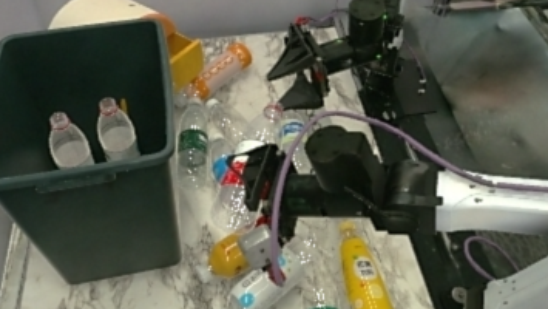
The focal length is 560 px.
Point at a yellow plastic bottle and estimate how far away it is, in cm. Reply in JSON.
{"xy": [365, 286], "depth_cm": 92.4}
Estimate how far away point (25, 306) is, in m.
0.966
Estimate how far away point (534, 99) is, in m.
1.316
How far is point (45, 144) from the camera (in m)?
1.036
